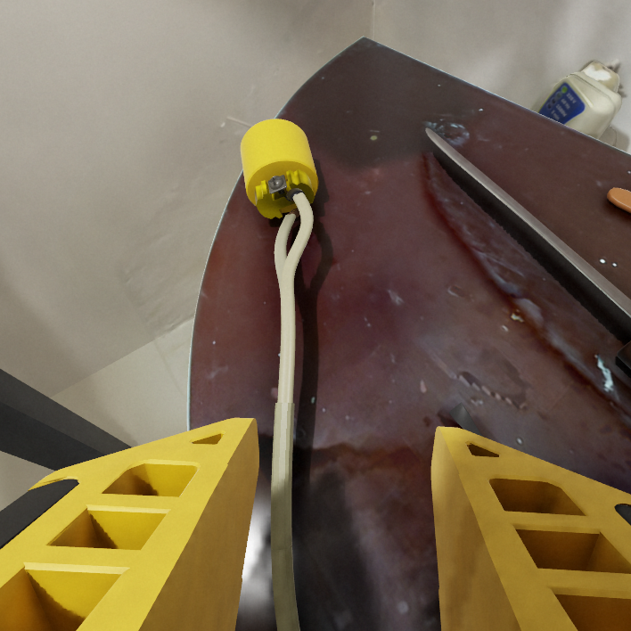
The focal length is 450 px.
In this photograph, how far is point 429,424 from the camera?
154mm

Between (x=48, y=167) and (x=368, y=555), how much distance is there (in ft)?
1.79

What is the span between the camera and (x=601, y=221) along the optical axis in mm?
189

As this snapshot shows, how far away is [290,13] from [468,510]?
605 millimetres

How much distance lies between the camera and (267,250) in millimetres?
195

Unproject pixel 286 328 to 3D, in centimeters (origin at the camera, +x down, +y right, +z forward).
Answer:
(0.3, -0.9, 14.5)

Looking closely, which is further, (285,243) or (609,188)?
(609,188)

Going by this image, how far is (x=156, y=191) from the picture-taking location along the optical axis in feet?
2.00

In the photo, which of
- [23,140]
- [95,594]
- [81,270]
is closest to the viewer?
[95,594]

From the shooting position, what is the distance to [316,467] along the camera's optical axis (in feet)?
0.49

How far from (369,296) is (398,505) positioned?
0.250 feet

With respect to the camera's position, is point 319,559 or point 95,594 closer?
point 95,594

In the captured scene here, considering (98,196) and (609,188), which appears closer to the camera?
(609,188)

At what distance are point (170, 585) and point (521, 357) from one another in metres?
0.14

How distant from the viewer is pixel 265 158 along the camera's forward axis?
179 millimetres

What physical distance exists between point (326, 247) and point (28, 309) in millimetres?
606

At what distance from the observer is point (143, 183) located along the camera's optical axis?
1.935 ft

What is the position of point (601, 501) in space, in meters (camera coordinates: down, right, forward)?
(0.026, 0.040, 0.063)

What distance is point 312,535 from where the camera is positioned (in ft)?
0.46

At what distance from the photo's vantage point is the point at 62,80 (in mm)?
451

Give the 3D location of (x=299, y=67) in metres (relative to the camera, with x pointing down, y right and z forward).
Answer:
(-0.336, -0.021, 0.580)

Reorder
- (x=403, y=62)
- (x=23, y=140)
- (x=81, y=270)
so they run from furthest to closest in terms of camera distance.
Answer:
(x=81, y=270) → (x=23, y=140) → (x=403, y=62)

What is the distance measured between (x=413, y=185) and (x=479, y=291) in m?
0.06
